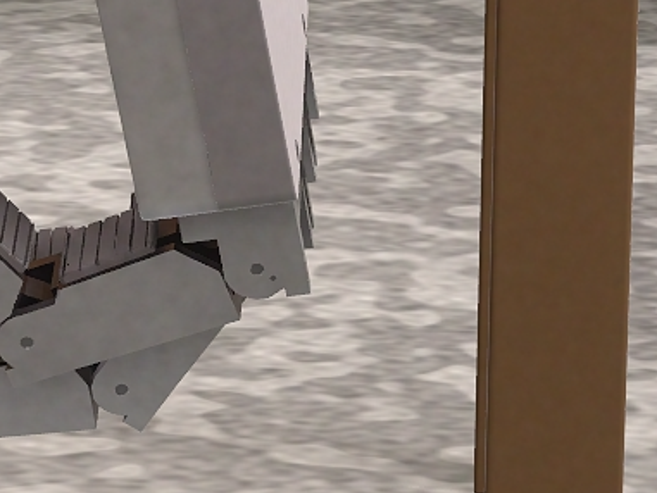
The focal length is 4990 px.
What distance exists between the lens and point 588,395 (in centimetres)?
161.9

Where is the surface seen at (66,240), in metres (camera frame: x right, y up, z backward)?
(-0.057, 0.001, -1.085)

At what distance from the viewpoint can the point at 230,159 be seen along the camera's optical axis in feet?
3.435

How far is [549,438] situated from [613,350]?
36 mm

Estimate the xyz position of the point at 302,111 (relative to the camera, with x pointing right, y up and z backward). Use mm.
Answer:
(-6, 30, -1089)

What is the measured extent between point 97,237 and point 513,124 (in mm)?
531

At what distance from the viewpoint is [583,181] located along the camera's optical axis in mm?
1603

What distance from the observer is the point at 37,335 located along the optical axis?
107.6 centimetres

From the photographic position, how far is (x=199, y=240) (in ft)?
3.492

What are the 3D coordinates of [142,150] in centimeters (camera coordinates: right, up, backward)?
(-3.9, 2.0, -104.6)

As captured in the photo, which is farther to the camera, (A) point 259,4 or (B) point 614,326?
(B) point 614,326

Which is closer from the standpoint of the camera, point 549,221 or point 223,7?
point 223,7

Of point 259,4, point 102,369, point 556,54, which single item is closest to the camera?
point 259,4

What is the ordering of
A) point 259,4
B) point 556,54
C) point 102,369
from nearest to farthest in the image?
point 259,4, point 102,369, point 556,54

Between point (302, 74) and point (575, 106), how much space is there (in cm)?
50.5

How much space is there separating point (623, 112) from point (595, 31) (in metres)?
0.028

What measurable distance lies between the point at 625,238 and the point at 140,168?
1.884 feet

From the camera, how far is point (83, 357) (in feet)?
3.538

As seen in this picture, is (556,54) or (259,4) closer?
(259,4)

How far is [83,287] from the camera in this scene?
1.070 m

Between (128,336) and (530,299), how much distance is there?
21.54 inches

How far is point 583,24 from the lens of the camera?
62.64 inches

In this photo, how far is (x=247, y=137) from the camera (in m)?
1.044
